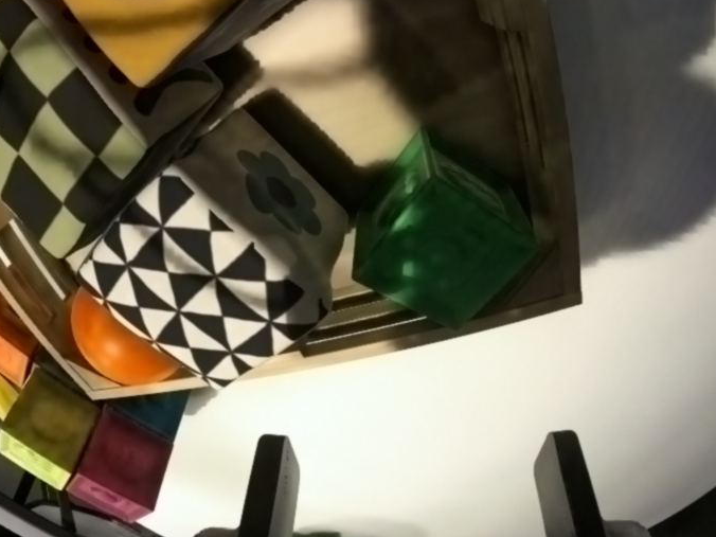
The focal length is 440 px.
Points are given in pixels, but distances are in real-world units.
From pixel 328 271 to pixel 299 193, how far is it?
0.037 m

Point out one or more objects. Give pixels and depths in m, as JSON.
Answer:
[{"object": "lime green block", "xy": [36, 435], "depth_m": 0.215}]

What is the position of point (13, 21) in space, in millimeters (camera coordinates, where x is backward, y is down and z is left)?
(-93, -73, 110)

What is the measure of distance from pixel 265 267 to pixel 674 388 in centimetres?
36.9

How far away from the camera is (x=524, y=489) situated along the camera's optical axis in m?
0.416

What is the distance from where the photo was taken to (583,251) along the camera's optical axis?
230 millimetres

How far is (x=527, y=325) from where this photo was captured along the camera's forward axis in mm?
265

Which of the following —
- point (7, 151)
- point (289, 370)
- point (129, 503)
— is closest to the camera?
point (7, 151)

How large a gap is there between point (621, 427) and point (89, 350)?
0.422 m

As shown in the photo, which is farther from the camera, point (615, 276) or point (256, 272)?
point (615, 276)

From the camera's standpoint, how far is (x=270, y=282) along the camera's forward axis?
0.143 meters

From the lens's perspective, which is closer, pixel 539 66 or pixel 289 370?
pixel 539 66

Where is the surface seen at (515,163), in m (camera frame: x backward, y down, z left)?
(-0.195, -0.049, -0.074)

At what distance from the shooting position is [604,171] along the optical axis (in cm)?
19.9

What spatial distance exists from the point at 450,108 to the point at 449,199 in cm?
5.5

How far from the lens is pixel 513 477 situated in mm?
395

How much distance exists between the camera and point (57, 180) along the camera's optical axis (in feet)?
0.400

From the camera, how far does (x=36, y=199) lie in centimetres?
12.7
